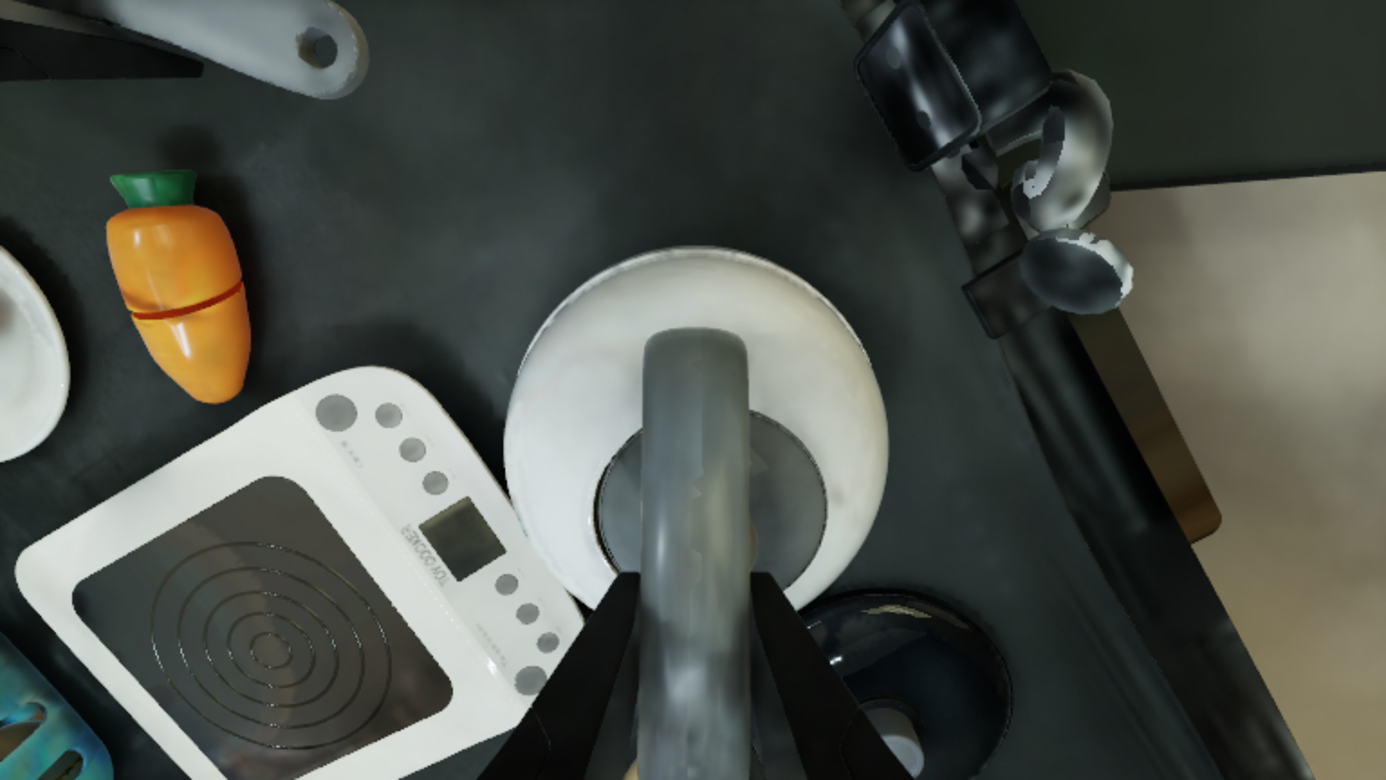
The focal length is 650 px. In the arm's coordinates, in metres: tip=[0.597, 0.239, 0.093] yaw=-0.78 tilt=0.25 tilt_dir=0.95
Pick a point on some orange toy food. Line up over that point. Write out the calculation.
Orange toy food: pixel (150, 242)
Going straight down, the gripper lands at: (691, 547)
Offset right in the picture ~ -0.178 m
Offset up in the picture ~ 0.059 m
Picture right, in the arm's axes = (cos(yaw), sin(yaw)) = (cos(-0.78), sin(-0.78)) = (0.711, -0.703)
Picture up, in the arm's axes = (-sin(yaw), cos(yaw)) = (0.703, 0.711)
Move = offset right * picture right + offset up * picture up = -0.178 * (0.711, -0.703) + 0.059 * (0.703, 0.711) = (-0.085, 0.167) m
Goal = tip + move = (0.597, 0.239) + (-0.085, 0.167) = (0.512, 0.406) m
Distance to move = sqrt((-0.085)**2 + 0.167**2) = 0.187 m
Lined up already (within 0.02 m)? 0.187 >= 0.02, so no
